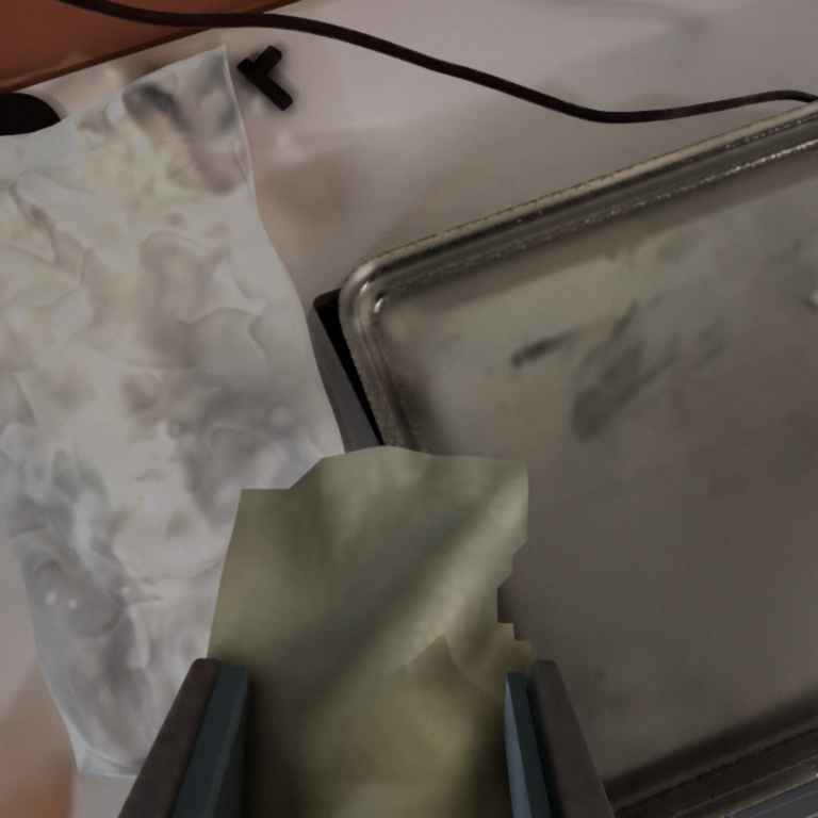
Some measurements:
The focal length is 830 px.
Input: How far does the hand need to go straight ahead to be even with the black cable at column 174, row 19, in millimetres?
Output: 207 millimetres ahead.
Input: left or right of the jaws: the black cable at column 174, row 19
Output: My answer: left.
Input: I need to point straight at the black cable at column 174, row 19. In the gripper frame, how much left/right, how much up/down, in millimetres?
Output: Move 72 millimetres left and 103 millimetres up.
